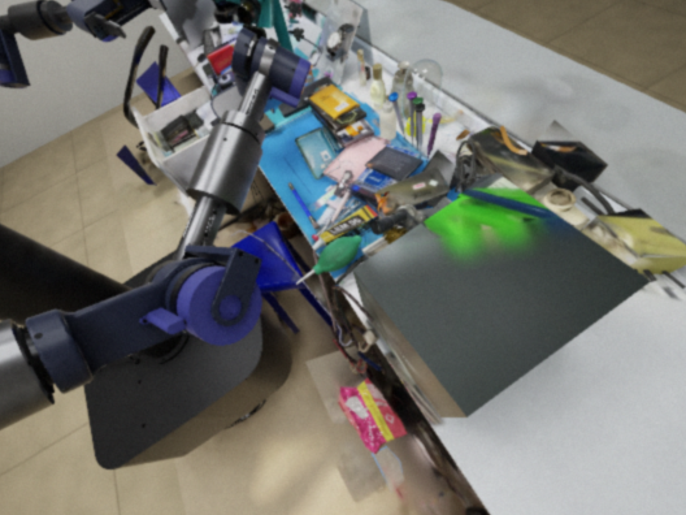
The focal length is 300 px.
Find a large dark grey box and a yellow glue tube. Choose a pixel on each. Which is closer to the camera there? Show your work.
Large dark grey box: pixel (538, 278), depth ≈ 31.0 cm
Yellow glue tube: pixel (368, 212), depth ≈ 59.9 cm
Comparison: 31.0 < 59.9
Closer: large dark grey box
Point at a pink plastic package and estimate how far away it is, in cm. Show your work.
Location: (387, 428)
Edges: (352, 424), (387, 402)
Size in the image = √((387 − 352)² + (424 − 402)²) = 41 px
Real size ≈ 11.8 cm
Distance from the camera = focal length × real size ÷ size in the image = 300 × 11.8 ÷ 41 = 86.3 cm
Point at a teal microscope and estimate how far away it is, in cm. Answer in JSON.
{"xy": [269, 9], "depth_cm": 69.1}
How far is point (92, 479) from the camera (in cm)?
118.8
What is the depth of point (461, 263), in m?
0.334
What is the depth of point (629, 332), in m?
0.428
